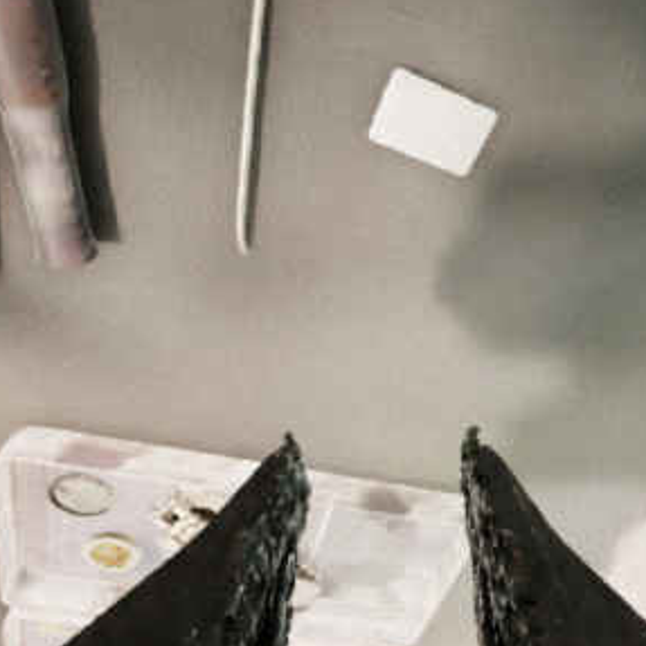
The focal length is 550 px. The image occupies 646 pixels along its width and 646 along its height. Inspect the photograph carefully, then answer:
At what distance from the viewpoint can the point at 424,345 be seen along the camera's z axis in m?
0.184

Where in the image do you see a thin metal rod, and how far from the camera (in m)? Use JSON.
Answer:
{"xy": [248, 138], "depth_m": 0.143}

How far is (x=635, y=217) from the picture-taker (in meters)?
0.151

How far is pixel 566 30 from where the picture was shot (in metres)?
0.125

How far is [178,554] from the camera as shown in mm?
80

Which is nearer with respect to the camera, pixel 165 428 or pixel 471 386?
pixel 471 386

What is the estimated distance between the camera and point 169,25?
134mm

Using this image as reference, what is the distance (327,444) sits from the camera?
213mm

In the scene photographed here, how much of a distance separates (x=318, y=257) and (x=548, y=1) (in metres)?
0.093

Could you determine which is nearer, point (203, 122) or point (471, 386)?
point (203, 122)

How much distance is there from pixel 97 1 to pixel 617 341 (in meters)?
0.180

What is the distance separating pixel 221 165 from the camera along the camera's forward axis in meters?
0.154

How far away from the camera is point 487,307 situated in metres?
0.173

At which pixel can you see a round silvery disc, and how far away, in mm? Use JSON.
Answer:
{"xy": [73, 500], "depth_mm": 232}

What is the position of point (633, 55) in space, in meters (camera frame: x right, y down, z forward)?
(0.080, -0.069, 0.126)

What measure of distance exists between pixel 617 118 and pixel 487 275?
5.8 cm

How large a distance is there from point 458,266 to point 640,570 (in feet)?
0.568

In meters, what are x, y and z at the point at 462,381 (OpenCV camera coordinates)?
(0.050, 0.020, 0.191)
